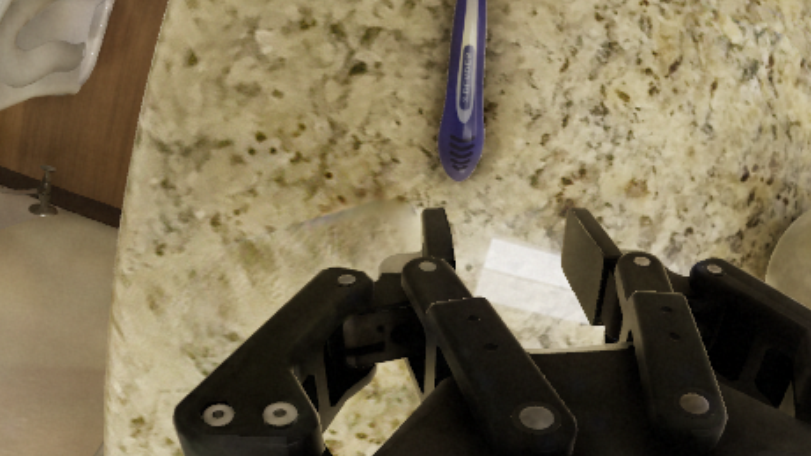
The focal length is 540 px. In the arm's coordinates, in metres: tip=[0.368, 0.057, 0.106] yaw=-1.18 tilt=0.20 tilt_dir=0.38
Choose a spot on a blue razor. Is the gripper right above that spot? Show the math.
Blue razor: at (458, 148)
Where the gripper would land: (479, 203)
Gap right in the image ≈ -0.011 m
Gap up in the image ≈ 0.024 m
Image right, in the arm's axes = (cos(yaw), sin(yaw)) = (cos(-1.18), sin(-1.18)) = (0.381, -0.925)
Image up, in the arm's axes = (-sin(yaw), cos(yaw)) = (0.925, 0.381)
Move = gap right × image right + gap up × image up = -0.011 × (0.381, -0.925) + 0.024 × (0.925, 0.381) = (0.018, 0.019) m
New position = tip + move = (0.368, 0.057) + (0.018, 0.019) = (0.386, 0.076) m
Distance to move = √(0.018² + 0.019²) = 0.026 m
Lined up (within 0.02 m)? 0.026 ≥ 0.02, so no
